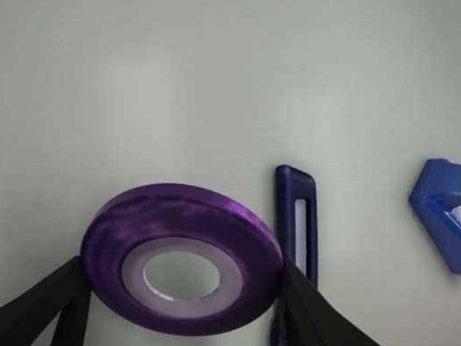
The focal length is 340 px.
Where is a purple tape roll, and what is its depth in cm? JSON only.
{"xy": [115, 231], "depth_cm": 9.6}
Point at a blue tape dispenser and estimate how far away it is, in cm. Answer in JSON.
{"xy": [459, 239], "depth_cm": 21.8}
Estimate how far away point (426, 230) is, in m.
0.245
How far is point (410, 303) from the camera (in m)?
0.240
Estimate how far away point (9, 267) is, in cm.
15.3
